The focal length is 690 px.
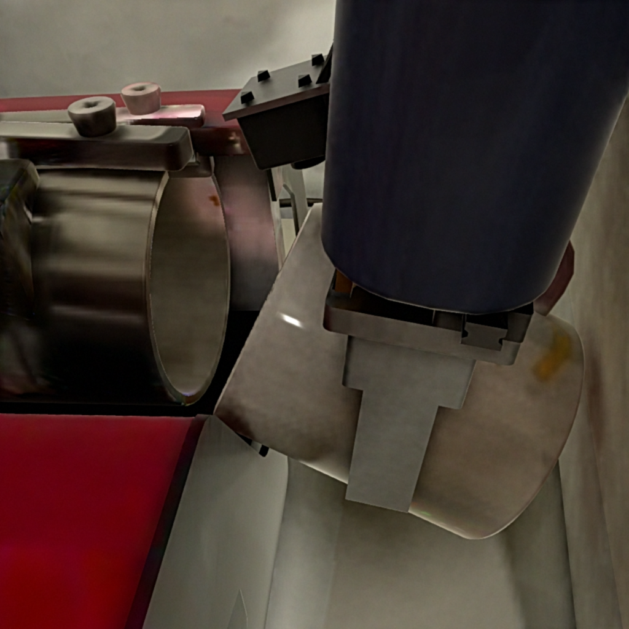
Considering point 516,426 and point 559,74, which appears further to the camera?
point 516,426

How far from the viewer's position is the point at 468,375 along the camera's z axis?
16.0 centimetres

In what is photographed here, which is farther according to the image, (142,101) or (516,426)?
(142,101)

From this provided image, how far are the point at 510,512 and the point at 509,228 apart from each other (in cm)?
12.5

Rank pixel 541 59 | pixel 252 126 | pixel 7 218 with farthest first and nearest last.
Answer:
pixel 7 218 > pixel 252 126 > pixel 541 59

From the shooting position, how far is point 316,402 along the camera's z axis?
19.7 cm

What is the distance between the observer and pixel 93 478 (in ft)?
0.461

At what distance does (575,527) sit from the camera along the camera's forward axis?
0.812 ft

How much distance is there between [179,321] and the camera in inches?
11.69

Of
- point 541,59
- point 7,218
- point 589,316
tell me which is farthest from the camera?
point 589,316

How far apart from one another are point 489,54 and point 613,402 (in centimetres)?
13.1

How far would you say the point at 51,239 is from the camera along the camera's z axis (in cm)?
21.4

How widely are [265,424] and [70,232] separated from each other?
0.084 m

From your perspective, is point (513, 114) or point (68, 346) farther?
point (68, 346)

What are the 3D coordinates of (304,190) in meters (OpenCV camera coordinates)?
(-0.005, -0.059, 0.326)

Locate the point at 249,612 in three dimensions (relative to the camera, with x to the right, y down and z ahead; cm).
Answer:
(-2.0, 9.1, 21.2)

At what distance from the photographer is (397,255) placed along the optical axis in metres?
0.113

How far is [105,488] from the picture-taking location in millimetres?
138

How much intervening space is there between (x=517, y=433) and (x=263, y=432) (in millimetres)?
74

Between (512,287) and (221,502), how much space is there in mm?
91

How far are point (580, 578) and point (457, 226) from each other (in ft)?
0.577

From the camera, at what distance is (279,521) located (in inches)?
10.82

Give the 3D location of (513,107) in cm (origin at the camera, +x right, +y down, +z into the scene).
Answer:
(2.7, -2.8, 9.4)
